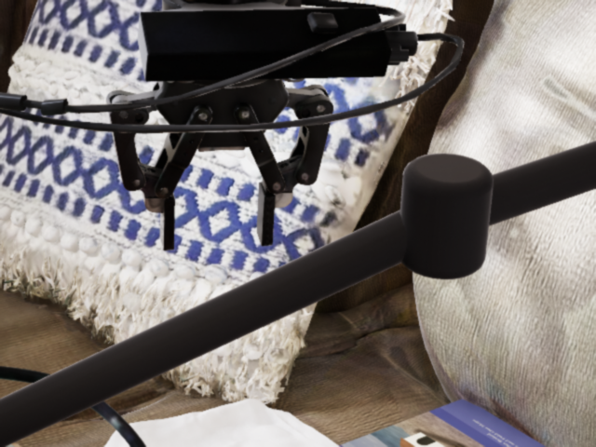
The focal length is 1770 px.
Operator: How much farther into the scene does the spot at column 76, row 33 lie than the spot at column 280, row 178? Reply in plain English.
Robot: It's 0.55m deeper.
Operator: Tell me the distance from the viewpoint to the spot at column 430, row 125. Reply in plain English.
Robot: Depth: 1.71m.
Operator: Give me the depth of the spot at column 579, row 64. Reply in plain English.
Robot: About 1.47m.
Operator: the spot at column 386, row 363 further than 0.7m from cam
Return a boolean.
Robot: True
